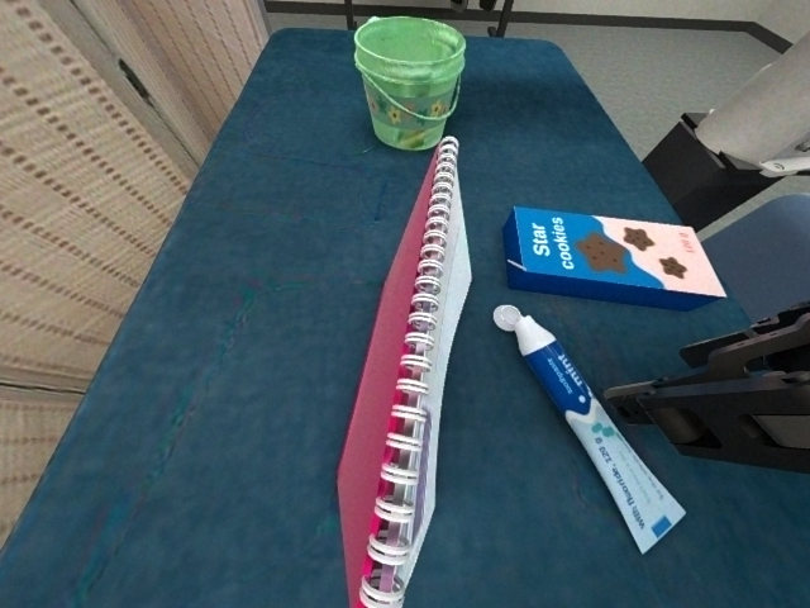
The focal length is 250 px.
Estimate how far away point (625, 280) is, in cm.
25.9
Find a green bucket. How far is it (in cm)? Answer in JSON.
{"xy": [404, 91], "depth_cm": 32.2}
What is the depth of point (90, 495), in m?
0.19
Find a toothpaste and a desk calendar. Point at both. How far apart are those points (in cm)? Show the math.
Toothpaste: at (658, 508), depth ≈ 19.9 cm
Desk calendar: at (420, 340), depth ≈ 8.9 cm
Offset in the image plane ≈ 25.2 cm
Depth offset = 19.9 − 8.9 = 11.0 cm
Straight-line distance = √(offset in the image plane² + depth offset²) = √(25.2² + 11.0²) = 27.5 cm
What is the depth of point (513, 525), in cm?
19.6
